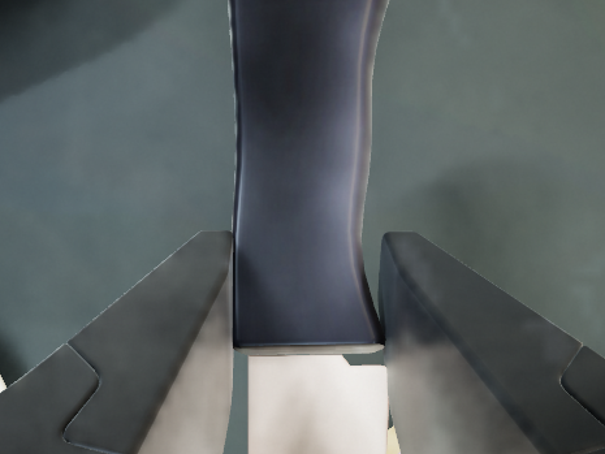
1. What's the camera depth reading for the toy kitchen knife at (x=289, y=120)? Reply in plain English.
I'd say 10.6 centimetres.
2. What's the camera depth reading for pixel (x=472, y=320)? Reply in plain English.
I'd say 8.0 centimetres.
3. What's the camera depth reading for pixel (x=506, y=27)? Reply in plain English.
I'd say 18.7 centimetres.
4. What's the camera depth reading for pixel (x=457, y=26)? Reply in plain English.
I'd say 18.6 centimetres.
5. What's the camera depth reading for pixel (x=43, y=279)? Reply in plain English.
I'd say 17.5 centimetres.
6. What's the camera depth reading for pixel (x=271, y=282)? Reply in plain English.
I'd say 10.2 centimetres.
